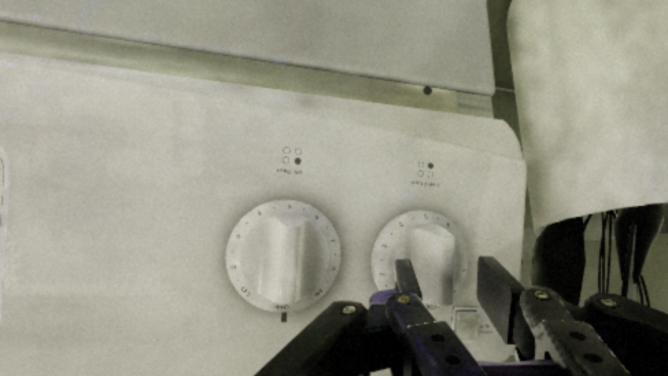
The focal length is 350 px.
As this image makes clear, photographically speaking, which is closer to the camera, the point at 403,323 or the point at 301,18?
the point at 403,323

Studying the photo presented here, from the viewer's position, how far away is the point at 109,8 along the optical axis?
0.690ft

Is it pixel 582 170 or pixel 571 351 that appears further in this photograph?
pixel 582 170

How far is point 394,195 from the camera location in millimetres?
193

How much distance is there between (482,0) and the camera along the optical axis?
26.9 cm

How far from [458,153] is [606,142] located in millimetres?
78

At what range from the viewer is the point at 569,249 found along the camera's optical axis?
21.5 centimetres

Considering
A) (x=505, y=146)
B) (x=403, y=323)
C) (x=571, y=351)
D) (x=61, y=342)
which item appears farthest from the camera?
(x=505, y=146)

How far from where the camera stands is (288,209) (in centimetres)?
17.3

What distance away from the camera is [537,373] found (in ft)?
0.26

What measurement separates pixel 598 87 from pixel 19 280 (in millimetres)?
303

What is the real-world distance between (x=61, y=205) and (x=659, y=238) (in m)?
0.53

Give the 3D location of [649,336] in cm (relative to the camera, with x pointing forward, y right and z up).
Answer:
(9.1, 8.8, -4.1)

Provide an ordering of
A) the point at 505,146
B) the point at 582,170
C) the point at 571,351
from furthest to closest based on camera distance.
1. the point at 505,146
2. the point at 582,170
3. the point at 571,351

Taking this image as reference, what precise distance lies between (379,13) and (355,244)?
0.16 meters

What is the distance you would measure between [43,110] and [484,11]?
0.913 feet

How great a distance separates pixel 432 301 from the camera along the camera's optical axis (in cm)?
16.4

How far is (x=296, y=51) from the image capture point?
22.6 centimetres

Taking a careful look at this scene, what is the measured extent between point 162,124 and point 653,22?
0.26 metres

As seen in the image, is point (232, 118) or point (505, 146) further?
point (505, 146)

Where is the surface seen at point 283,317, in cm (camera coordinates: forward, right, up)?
(17.9, -2.5, -6.6)

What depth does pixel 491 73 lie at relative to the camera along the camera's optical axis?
252 millimetres

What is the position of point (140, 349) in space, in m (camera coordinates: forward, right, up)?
(0.167, -0.089, -0.075)
